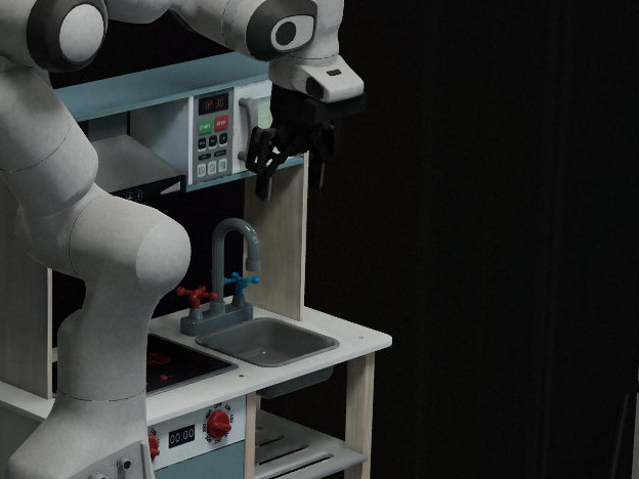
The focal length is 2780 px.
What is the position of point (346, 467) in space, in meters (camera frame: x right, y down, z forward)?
(0.040, 0.336, 4.110)

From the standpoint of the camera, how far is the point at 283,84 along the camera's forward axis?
3.591 meters

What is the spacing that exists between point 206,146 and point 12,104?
770 mm

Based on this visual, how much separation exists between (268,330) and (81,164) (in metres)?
0.941

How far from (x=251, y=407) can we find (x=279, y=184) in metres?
0.382

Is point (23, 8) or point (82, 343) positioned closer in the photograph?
point (23, 8)

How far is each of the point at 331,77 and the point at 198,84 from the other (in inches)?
16.09

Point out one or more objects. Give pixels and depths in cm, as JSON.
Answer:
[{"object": "sink basin", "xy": [282, 345], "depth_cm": 417.2}]

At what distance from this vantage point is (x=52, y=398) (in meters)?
3.843

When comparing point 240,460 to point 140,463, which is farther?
point 240,460

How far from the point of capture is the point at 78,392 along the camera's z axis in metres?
3.432

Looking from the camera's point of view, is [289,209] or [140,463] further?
[289,209]

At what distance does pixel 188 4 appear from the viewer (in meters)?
3.541

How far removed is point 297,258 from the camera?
4156 mm

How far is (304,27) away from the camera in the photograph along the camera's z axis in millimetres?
3513

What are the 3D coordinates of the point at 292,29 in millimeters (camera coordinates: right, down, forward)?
(-34, -265, 3500)

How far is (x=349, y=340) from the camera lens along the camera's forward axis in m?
4.106

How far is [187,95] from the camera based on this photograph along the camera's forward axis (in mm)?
3895
